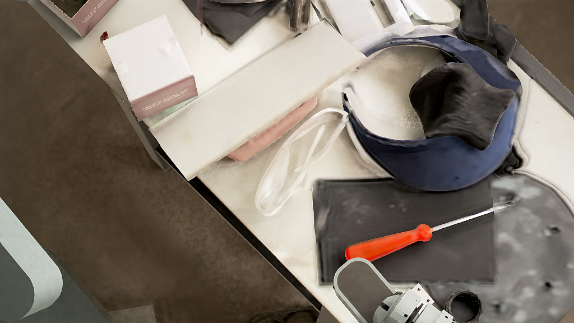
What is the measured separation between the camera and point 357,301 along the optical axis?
146.3 centimetres

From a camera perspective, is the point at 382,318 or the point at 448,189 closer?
the point at 382,318

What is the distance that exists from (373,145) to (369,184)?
5.9 centimetres

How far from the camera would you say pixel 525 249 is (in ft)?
5.636

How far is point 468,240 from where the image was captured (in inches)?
67.68

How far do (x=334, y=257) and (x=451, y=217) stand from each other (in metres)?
0.155

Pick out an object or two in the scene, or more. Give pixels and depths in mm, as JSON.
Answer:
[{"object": "white cover plates", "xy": [350, 15], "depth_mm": 1762}, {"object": "white board", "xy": [267, 115], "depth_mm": 1668}, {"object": "red screwdriver", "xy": [370, 248], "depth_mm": 1691}, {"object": "black cloth", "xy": [475, 115], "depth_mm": 1676}]

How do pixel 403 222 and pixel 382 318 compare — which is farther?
pixel 403 222

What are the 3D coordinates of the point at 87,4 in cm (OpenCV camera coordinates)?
(-24.7, -19.4, 169.3)

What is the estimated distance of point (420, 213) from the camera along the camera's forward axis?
1.726m

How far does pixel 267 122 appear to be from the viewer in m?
1.657

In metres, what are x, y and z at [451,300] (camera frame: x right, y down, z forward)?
(0.202, 0.171, 1.684)

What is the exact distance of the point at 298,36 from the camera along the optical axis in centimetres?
175.7

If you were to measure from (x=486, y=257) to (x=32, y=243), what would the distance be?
0.834 m

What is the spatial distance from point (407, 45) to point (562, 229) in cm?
30.3

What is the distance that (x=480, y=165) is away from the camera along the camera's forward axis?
1.722m

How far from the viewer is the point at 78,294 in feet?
7.036
